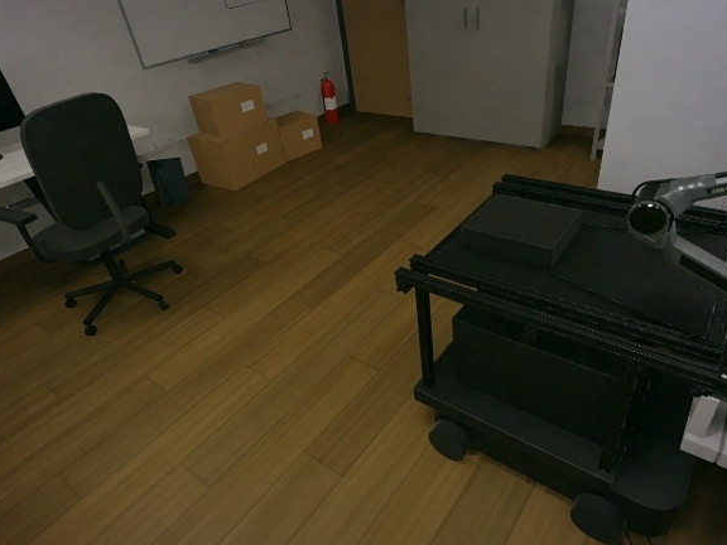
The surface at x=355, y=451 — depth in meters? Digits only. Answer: 1.72
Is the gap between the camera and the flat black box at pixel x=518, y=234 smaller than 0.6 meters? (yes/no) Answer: no
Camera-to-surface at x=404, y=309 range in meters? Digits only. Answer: 2.35
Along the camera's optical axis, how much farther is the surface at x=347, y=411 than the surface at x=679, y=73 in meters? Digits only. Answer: 0.44
